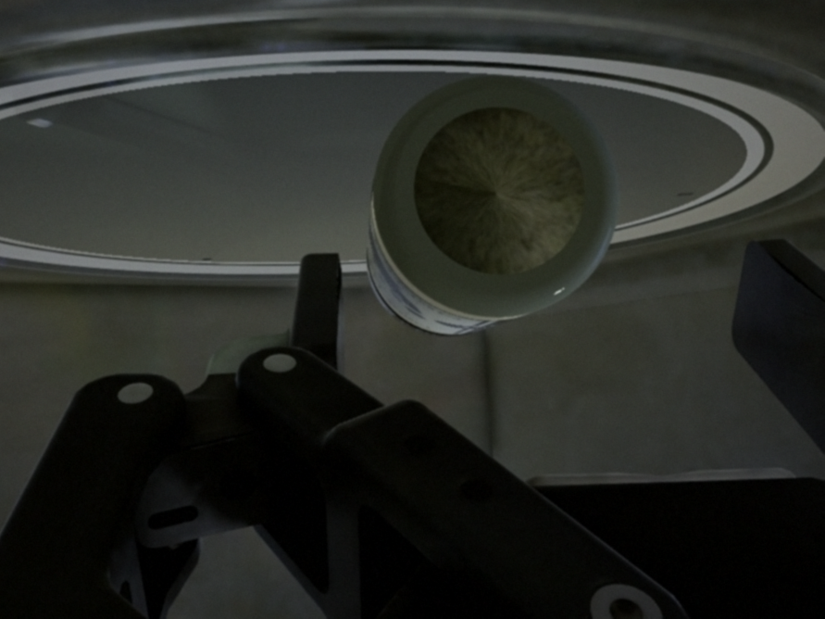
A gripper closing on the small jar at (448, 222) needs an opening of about 46 mm.
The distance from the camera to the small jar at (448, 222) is 152 mm.
